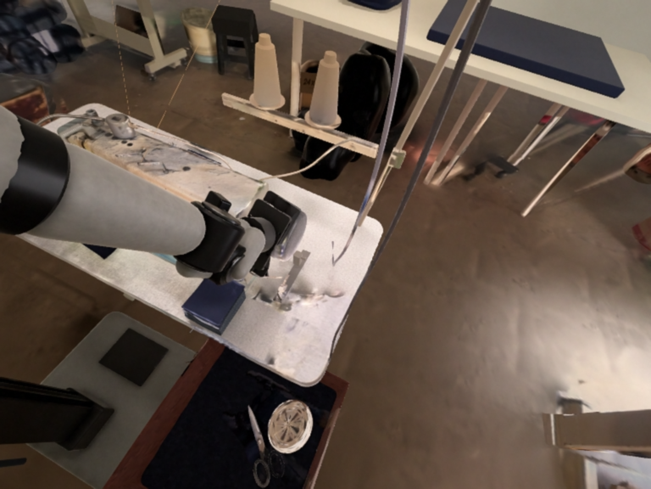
Depth reading at the scissors seen at <256, 434> (centimetres)? Roughly is fine.
=> 64 centimeters.
Estimate how far from the lens pixel <106, 457> is. (in centimetres) Roughly is fine.
=> The camera is 92 centimeters from pixel <106, 457>.
What's the camera's distance to the beige cone seen at <316, 124> (centimetres)? Roughly is fine.
=> Somewhere near 64 centimeters.
the depth at pixel <106, 226> (centimetres)? Roughly is fine.
=> Estimated at 18 centimeters.
Distance from pixel <233, 190> to the scissors seen at <256, 434> (centimetres)? Roughly is fine.
=> It comes to 55 centimeters.
Please determine whether pixel <219, 242> is closer to the camera than pixel <51, 137>. (Y/N)
=> N.
In this picture, how far from the camera is pixel <233, 190> (centimetres)? Roughly is fine.
=> The camera is 54 centimeters from pixel <233, 190>.
Is pixel <209, 467> at less than 45 centimeters from the camera? (Y/N)
=> N.
